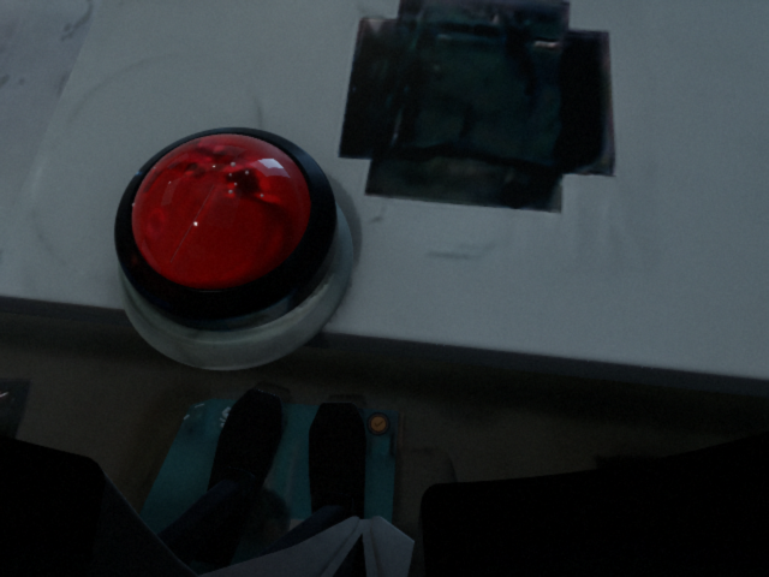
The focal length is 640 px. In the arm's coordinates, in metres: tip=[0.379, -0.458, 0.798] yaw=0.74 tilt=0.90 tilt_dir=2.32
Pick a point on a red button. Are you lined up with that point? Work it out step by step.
Red button: at (262, 257)
Where the gripper would land if lowered vertically: (384, 570)
Error right in the image ≈ -0.049 m
Error up in the image ≈ 0.118 m
Image right, in the arm's axes = (cos(yaw), sin(yaw)) = (cos(0.74), sin(0.74)) = (0.738, 0.674)
Image up, in the arm's axes = (-sin(yaw), cos(yaw)) = (-0.674, 0.738)
Move = error right * image right + error up * image up = -0.049 * (0.738, 0.674) + 0.118 * (-0.674, 0.738) = (-0.116, 0.054) m
Goal = tip + move = (0.379, -0.458) + (-0.116, 0.054) = (0.263, -0.404) m
Length of the move = sqrt((-0.116)^2 + 0.054^2) = 0.128 m
Lined up (within 0.02 m)? 0.128 >= 0.02, so no
